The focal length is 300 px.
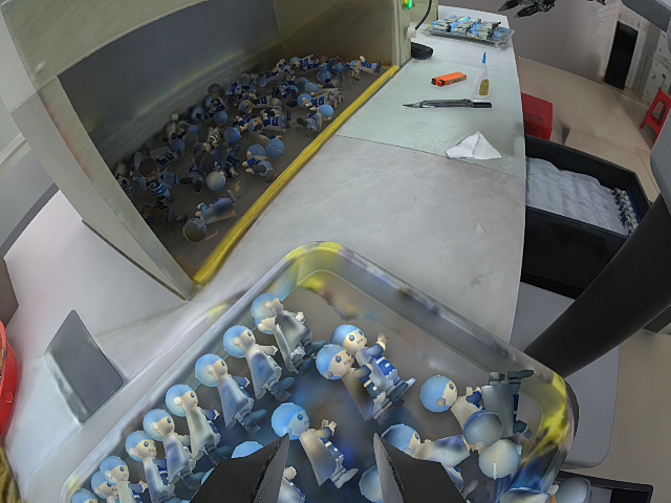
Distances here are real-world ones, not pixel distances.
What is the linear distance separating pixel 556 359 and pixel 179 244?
2.269ft

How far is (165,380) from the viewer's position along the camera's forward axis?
7.41 inches

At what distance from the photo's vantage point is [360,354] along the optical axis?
0.612ft

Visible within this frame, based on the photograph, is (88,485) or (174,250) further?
(174,250)

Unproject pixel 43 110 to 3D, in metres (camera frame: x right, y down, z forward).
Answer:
(-0.166, -0.080, 0.102)

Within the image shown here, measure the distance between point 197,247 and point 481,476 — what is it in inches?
12.31

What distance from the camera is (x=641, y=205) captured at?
0.648 m

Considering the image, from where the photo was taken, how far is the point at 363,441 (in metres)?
0.171

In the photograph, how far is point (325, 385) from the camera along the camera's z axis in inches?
7.82

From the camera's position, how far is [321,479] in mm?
138

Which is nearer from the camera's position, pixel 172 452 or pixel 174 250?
pixel 172 452

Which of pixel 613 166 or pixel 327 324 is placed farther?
pixel 613 166

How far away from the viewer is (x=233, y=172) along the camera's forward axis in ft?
1.089

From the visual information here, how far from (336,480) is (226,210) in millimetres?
253

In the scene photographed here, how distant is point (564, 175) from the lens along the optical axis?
31.78 inches

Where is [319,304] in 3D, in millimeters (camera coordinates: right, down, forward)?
(-13, 42, 239)

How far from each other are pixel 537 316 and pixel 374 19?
0.826 meters
